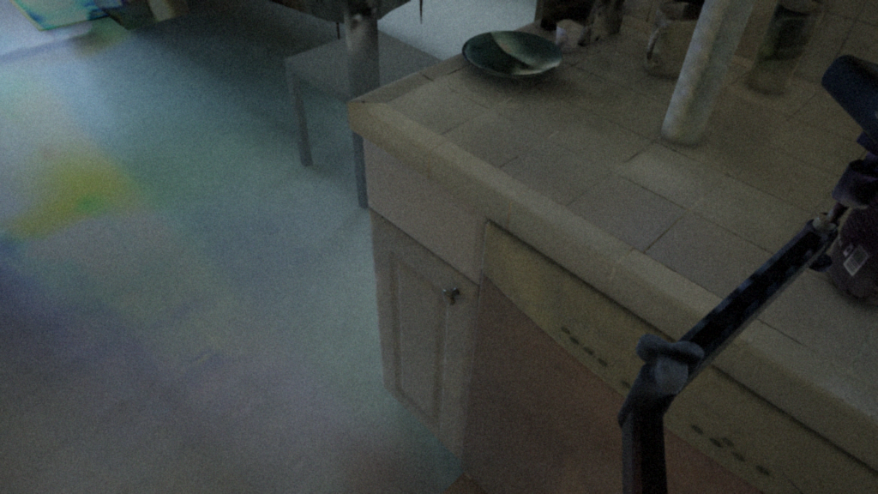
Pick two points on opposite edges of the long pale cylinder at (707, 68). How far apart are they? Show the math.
True span ≈ 5.7 cm
Edge pixels: (685, 60), (725, 76)
Span in pixels = √((725 - 685)² + (76 - 60)²) = 43 px
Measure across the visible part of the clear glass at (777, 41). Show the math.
True span ≈ 6.9 cm
Edge pixels: (763, 34), (803, 53)
Span in pixels = √((803 - 763)² + (53 - 34)²) = 44 px
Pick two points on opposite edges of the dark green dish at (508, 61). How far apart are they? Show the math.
True span ≈ 17.7 cm
Edge pixels: (462, 54), (562, 54)
Span in pixels = 562 - 462 = 100 px
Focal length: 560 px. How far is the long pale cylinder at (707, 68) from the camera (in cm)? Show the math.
Depth = focal length × true span / span in pixels = 560 × 5.7 / 43 = 74.2 cm
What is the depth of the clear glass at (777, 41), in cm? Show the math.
Depth = focal length × true span / span in pixels = 560 × 6.9 / 44 = 87.8 cm
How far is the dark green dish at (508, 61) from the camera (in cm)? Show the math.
Depth = focal length × true span / span in pixels = 560 × 17.7 / 100 = 99.1 cm
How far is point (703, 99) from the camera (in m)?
0.784
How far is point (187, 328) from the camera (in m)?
1.707
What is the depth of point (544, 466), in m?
1.002
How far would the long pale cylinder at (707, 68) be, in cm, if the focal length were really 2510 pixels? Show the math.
Depth = focal length × true span / span in pixels = 2510 × 5.7 / 43 = 332.7 cm
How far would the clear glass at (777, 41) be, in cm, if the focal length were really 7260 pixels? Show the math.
Depth = focal length × true span / span in pixels = 7260 × 6.9 / 44 = 1138.5 cm
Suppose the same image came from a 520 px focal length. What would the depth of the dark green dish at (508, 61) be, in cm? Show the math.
Depth = focal length × true span / span in pixels = 520 × 17.7 / 100 = 92.0 cm
